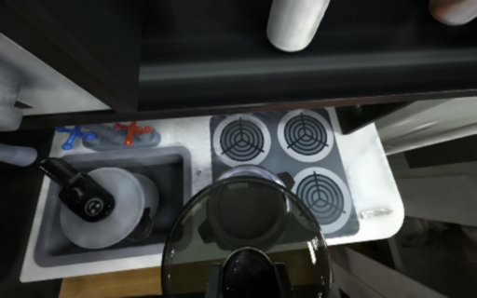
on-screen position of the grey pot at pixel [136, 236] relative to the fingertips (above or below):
Above
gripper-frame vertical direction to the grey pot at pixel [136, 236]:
Down
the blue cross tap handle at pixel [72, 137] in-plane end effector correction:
Left 26.9 centimeters; up 3.8 centimeters
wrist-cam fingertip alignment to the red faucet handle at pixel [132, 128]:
Left 17.7 centimeters; up 5.0 centimeters
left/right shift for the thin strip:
Right 24.9 centimeters
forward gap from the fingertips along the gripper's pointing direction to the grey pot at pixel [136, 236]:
13.1 centimeters
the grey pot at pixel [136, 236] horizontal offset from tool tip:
Left 17.5 centimeters
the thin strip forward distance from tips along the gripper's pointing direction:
16.2 centimeters
